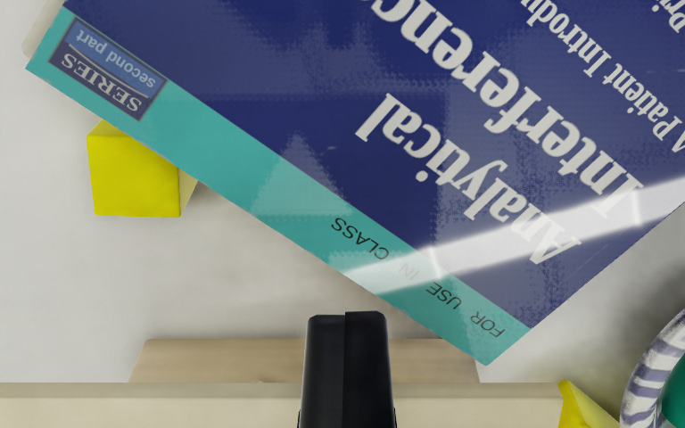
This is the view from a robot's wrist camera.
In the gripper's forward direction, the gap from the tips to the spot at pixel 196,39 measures 0.10 m.
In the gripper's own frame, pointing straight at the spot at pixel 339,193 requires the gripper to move down.
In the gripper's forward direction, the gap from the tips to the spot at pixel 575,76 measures 0.10 m.
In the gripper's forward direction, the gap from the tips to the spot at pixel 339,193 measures 0.10 m.
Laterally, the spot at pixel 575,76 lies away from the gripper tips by 0.07 m to the right.
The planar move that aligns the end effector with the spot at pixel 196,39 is 0.04 m to the left and 0.03 m up.
